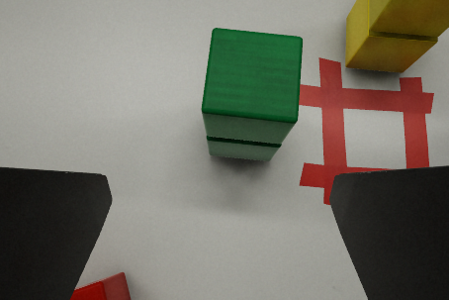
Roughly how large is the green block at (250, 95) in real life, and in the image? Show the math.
Actual size ~ 6.4 cm
Edge pixels: (246, 140), (258, 31)
Size in the image = sqrt((258 - 246)**2 + (140 - 31)**2) = 110 px
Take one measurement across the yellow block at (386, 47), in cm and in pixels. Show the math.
Actual size ~ 6.6 cm
Edge pixels: (347, 17), (410, 66)
Size in the image = sqrt((410 - 347)**2 + (66 - 17)**2) = 80 px
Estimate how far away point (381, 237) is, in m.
0.079
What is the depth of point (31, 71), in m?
0.286
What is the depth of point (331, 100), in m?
0.280
